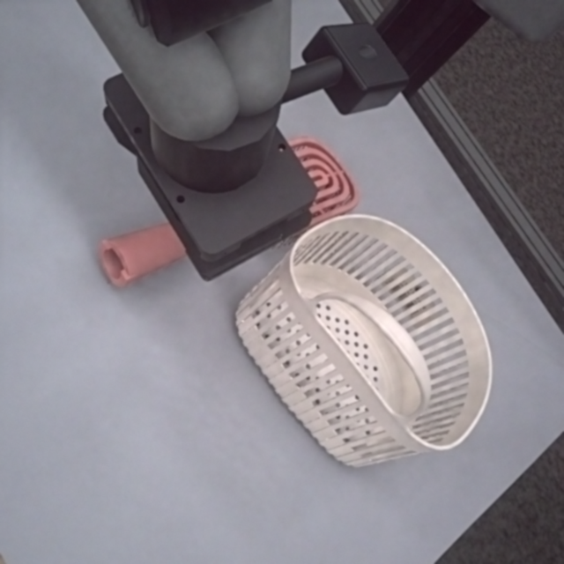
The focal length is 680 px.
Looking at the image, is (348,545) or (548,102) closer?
(348,545)

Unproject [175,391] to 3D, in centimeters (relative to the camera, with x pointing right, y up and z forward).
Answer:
(-7.1, -7.3, 45.3)

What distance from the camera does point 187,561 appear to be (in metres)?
0.41

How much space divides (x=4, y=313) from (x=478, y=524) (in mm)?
1176

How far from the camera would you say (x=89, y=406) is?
0.42 metres

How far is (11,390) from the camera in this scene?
16.06 inches

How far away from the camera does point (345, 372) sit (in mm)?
410

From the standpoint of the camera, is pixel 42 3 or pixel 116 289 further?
pixel 42 3

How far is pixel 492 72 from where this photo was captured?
1.97 m

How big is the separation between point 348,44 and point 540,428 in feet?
1.31

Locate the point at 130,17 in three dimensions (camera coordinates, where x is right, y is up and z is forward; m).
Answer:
(-0.051, 0.090, 0.231)

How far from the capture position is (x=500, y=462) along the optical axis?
0.55 m

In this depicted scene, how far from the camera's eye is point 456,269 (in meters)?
0.62

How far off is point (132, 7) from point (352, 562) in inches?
15.03

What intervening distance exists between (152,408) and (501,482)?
29.3cm

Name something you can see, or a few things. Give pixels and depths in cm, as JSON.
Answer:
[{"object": "pink hairbrush", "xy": [143, 258], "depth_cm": 43.8}, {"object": "white slotted basket", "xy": [361, 307], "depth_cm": 35.9}]

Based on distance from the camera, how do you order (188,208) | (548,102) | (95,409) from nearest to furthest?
(188,208) < (95,409) < (548,102)

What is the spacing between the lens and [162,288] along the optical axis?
47.8cm
